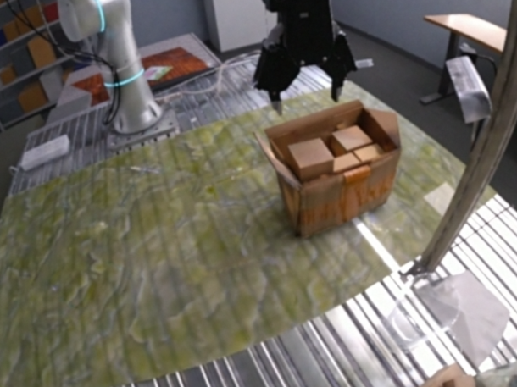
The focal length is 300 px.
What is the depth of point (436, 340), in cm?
34.8
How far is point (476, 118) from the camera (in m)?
0.185
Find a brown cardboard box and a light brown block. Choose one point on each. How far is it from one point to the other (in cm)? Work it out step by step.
Brown cardboard box: at (347, 190), depth ≈ 48.7 cm
Light brown block: at (316, 156), depth ≈ 45.3 cm
Offset across the image ≈ 8.5 cm
Depth offset = 48.7 − 45.3 = 3.4 cm
Distance = √(offset across the image² + depth offset²) = √(8.5² + 3.4²) = 9.2 cm
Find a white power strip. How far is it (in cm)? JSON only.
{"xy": [63, 146], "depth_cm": 78.8}
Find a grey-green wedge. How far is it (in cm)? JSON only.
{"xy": [497, 384], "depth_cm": 24.1}
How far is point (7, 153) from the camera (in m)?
0.968
